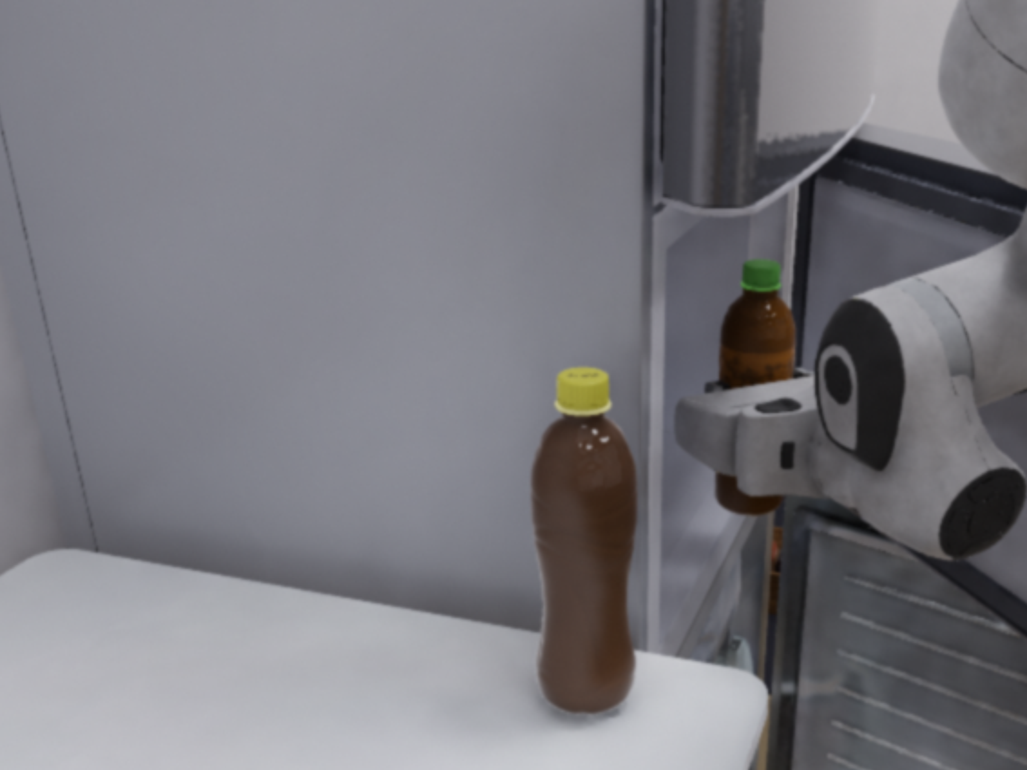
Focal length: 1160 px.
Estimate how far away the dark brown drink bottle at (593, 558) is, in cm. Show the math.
True size ≈ 5.7 cm
Opposite edges: (536, 558), (631, 558)
Apparent size = 631 - 536 = 95 px
Depth = focal length * true size / apparent size = 1160 * 5.7 / 95 = 69.6 cm
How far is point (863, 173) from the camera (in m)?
1.052
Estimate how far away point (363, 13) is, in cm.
70.4
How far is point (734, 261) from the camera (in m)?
1.190
